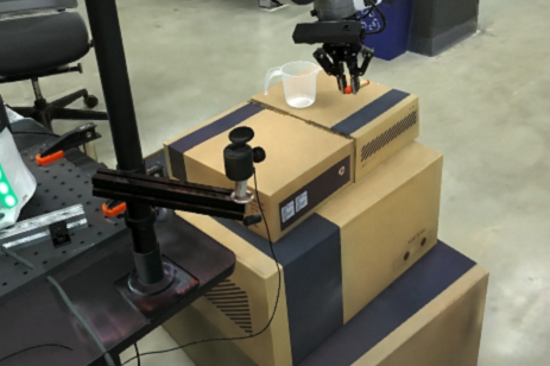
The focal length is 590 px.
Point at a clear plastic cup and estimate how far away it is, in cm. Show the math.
Position in the image: (303, 80)
Opposite edges: (286, 103), (296, 62)
Size in pixels = sqrt((296 - 286)**2 + (103 - 62)**2) = 42 px
Actual size ~ 10.0 cm
Distance from the camera = focal length * actual size / size in pixels = 590 * 10.0 / 42 = 140.5 cm
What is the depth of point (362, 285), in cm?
127.4
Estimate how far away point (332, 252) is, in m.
1.151
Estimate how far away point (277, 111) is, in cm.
134.8
